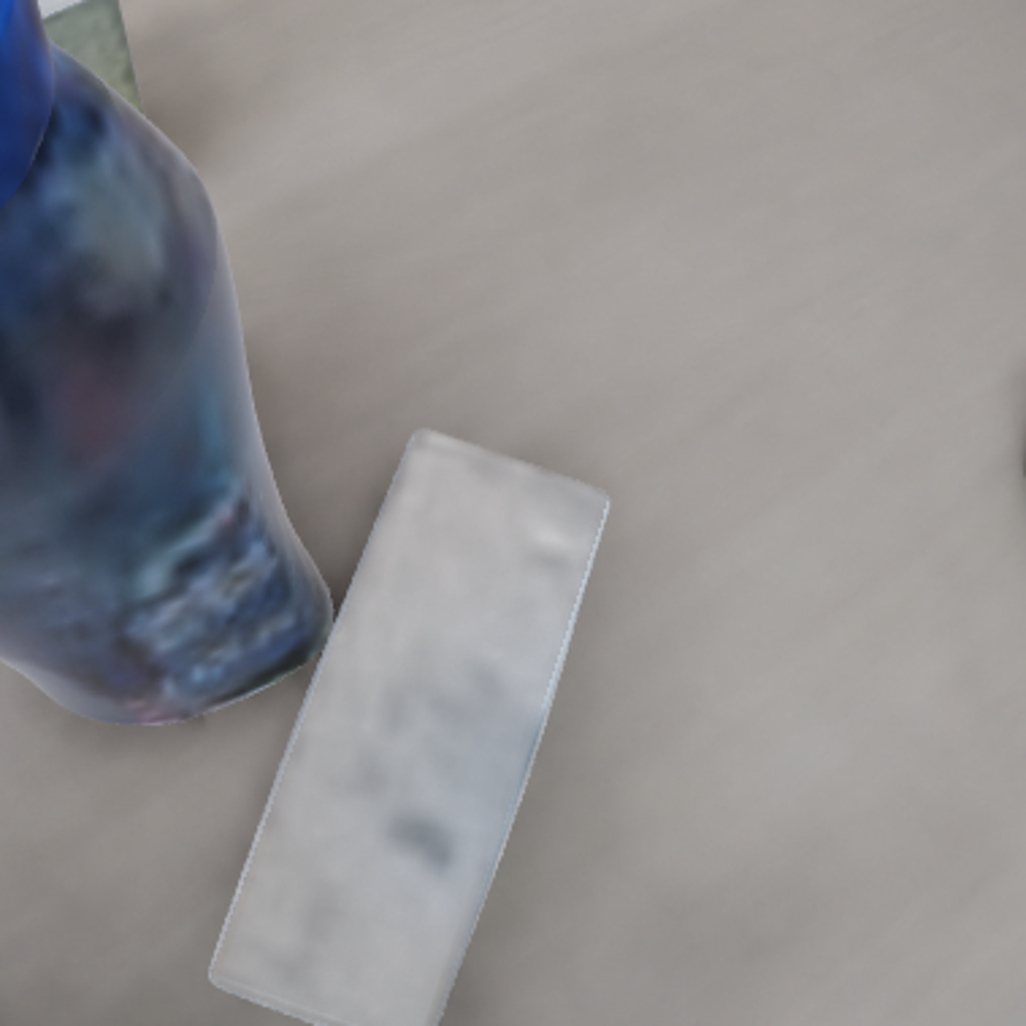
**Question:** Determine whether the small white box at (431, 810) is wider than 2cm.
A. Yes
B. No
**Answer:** A. Yes

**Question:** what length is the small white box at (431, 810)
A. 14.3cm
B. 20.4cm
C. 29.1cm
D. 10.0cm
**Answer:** D. 10.0cm

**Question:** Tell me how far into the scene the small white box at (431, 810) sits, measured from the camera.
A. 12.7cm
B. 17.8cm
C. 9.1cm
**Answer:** B. 17.8cm

